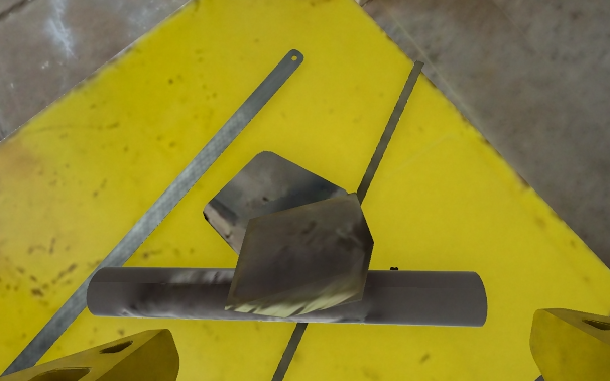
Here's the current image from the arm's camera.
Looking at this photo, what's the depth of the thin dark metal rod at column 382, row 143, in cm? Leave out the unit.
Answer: 22.4
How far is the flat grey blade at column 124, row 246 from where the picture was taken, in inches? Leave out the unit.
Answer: 9.0
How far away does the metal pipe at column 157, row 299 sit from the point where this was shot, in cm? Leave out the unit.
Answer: 19.2
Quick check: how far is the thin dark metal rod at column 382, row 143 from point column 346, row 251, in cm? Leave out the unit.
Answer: 9.4
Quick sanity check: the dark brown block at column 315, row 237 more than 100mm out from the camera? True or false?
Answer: True
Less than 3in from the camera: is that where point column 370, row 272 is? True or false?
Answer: False
